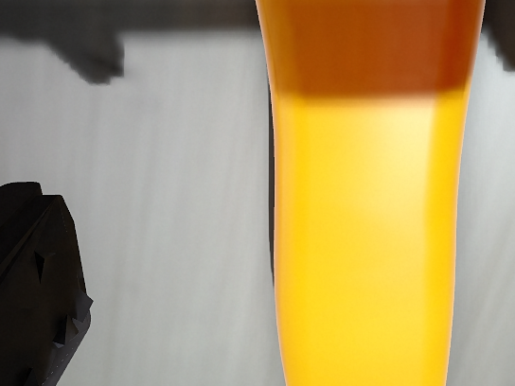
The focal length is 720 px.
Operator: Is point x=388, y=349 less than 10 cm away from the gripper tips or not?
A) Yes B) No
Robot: A
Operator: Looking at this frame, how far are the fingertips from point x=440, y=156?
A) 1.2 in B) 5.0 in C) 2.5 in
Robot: A
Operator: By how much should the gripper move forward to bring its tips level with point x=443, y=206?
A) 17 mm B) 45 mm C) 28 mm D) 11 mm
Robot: C
